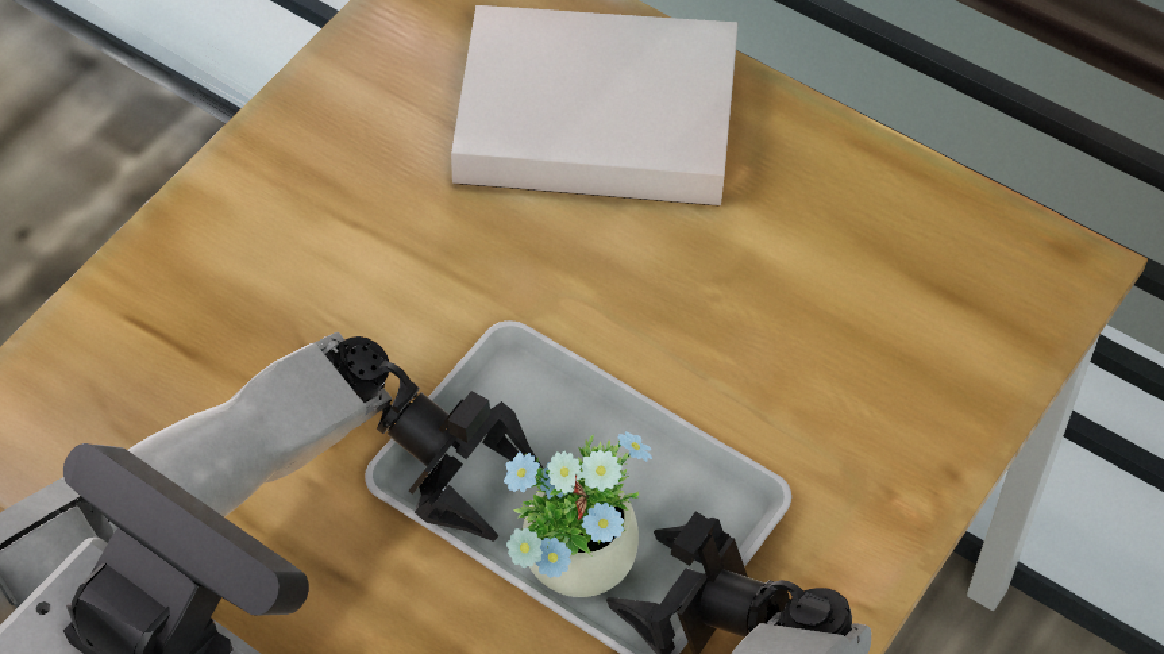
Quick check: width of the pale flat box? approximately 0.32 m
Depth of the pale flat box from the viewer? approximately 2.60 m
